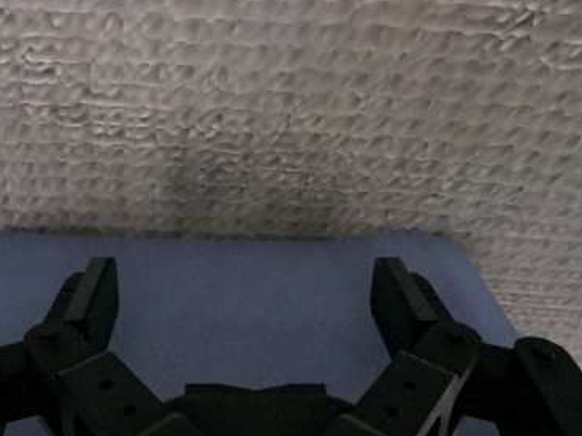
From this vantage point, how far off is the spot at pixel <221, 435>? [cm] Leave out the unit.
=> 10.4
Hey, which is nearer the camera, the spot at pixel <413, 428> or the spot at pixel <254, 271>?
=> spot at pixel <413, 428>
From this vantage point, how far off is the spot at pixel <493, 376>? [cm] Leave out the unit.
=> 13.3
Find the distance between the spot at pixel <35, 281> and the spot at pixel <254, 271>. [cm] Leave out the unit.
=> 8.2
